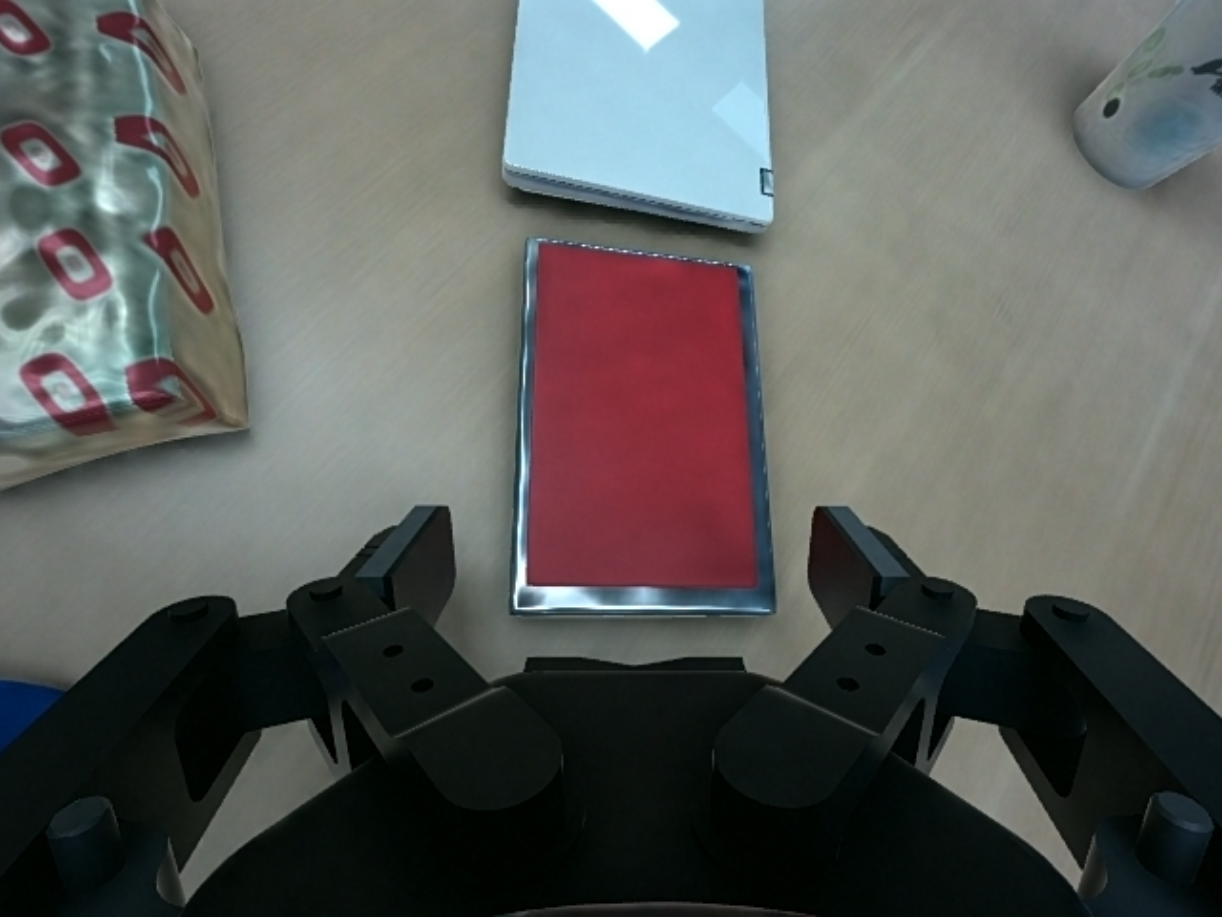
* **the red rectangular box near 648,373 depth:** 8 inches
* **the red rectangular box near 648,373 longest dimension:** 5 inches
* **true width of the red rectangular box near 648,373:** 3 inches
